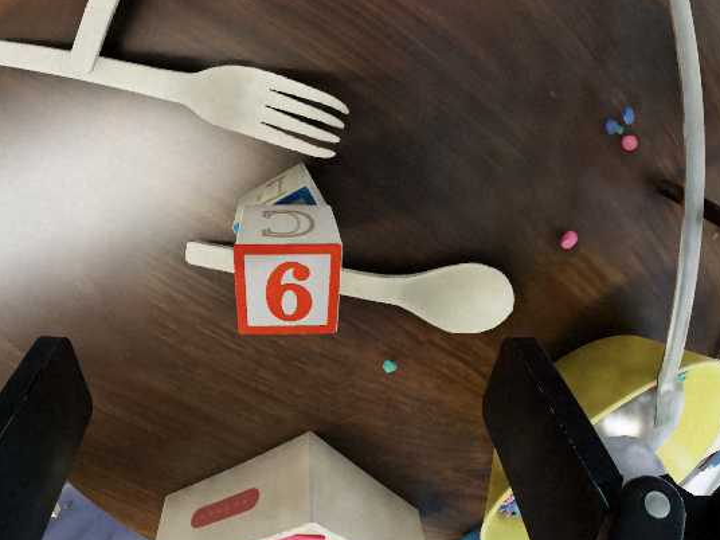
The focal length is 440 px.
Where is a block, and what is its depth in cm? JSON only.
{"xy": [304, 278], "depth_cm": 11.9}
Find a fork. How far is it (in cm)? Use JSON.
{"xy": [243, 90], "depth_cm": 15.2}
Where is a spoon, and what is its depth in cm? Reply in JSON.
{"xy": [466, 301], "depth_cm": 19.2}
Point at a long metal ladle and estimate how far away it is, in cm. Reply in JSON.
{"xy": [652, 407], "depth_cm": 13.6}
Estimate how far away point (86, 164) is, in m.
0.166
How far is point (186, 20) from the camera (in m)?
0.141
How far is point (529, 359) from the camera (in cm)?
6.9
